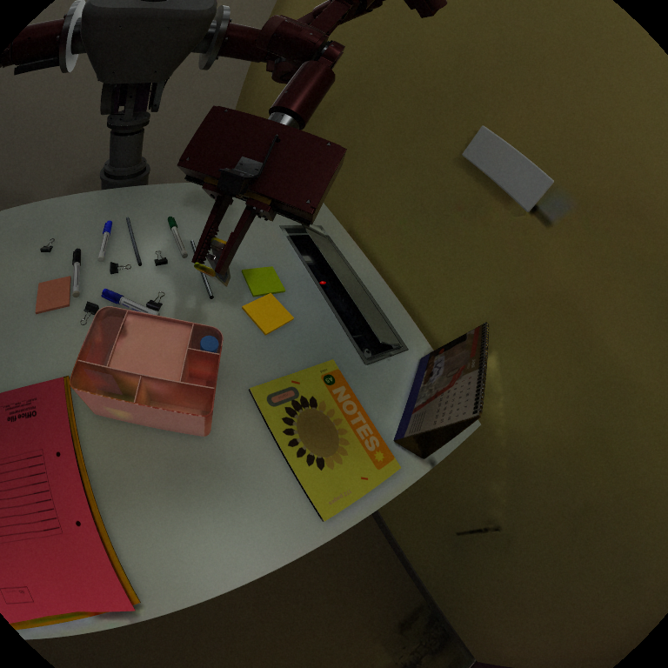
Give me the depth of the yellow folder at <117, 565>.
A) 23 cm B) 11 cm C) 5 cm D) 49 cm
-> A
Not the pixel distance, the real one: how far is the desk calendar at <456, 369> from the grey cable hatch at <374, 359>?
A) 17 cm B) 10 cm
-> A
the camera and the grey cable hatch at <374, 359> more than 30 cm apart?
A) No B) Yes
-> B
What distance is the desk calendar at <456, 369> from the camera at?
A) 6 cm B) 12 cm C) 53 cm D) 26 cm
-> C
the yellow notebook at <303, 417> or the pink organizer at <150, 357> nearer to camera
A) the pink organizer B) the yellow notebook
-> A
What's the depth to point <294, 109>?
A) 17 cm B) 25 cm
-> B
Point <250, 307> is further than point <284, 131> by how much?
A) 86 cm B) 30 cm C) 18 cm D) 51 cm
-> B
